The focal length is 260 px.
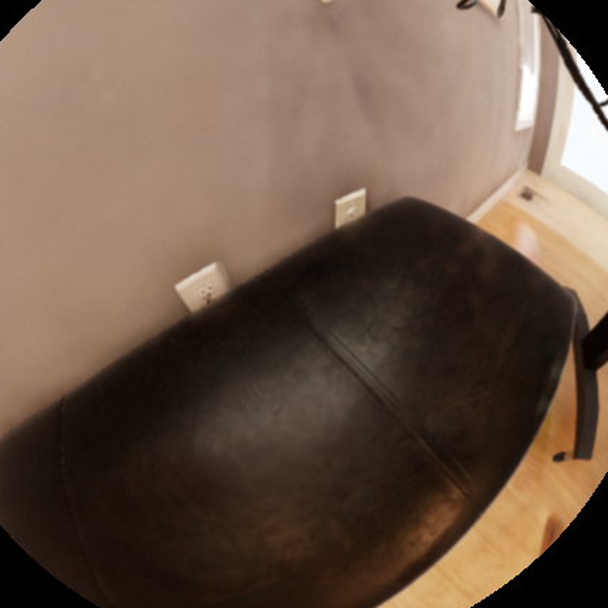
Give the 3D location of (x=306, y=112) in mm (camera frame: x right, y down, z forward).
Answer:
(9, -269, 293)

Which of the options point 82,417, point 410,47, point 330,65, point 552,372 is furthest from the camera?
point 410,47

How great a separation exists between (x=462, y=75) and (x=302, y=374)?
0.830 m

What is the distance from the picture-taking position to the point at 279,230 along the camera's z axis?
1.324ft

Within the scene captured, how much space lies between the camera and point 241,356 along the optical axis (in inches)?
11.08

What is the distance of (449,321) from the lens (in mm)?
274

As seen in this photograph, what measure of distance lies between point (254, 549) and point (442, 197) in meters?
0.917

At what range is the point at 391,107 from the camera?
0.365 m

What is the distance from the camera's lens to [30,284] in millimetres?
192

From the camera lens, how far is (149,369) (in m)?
0.282

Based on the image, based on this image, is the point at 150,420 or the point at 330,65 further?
the point at 330,65

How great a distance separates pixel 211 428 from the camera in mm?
228

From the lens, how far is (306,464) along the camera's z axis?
20.2 cm

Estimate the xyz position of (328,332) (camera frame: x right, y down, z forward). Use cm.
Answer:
(2.7, 3.2, 28.8)

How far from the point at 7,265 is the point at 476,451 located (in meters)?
0.559

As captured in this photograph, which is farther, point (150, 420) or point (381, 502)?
point (150, 420)

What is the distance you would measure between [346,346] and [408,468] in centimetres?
14.4
